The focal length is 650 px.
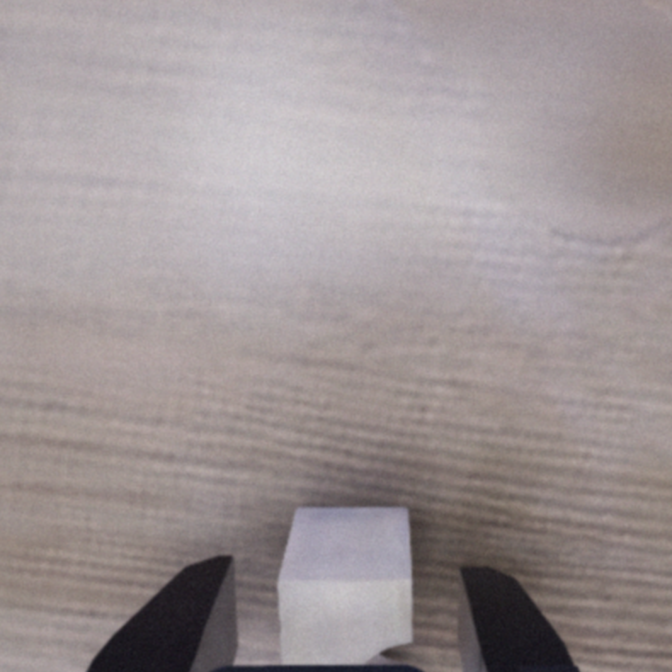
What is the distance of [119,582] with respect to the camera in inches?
7.11

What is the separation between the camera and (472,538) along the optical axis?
169 mm

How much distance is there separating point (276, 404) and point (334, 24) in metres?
0.09

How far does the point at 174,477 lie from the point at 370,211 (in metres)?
0.08

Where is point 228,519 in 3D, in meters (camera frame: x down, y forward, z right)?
(0.047, 0.173, -0.027)

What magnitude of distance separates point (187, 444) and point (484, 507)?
0.252ft

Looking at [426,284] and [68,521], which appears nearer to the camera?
[426,284]

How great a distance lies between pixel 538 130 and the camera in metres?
0.14

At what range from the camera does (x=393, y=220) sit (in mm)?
148

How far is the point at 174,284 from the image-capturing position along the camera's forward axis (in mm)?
157

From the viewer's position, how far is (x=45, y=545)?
179 mm

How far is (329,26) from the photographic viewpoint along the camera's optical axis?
13.8 centimetres

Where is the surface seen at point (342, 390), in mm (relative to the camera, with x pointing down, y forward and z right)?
(13, 161, 2)

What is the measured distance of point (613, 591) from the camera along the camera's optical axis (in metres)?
0.17

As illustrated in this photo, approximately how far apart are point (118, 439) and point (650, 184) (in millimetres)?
143

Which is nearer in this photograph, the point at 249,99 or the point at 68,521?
the point at 249,99
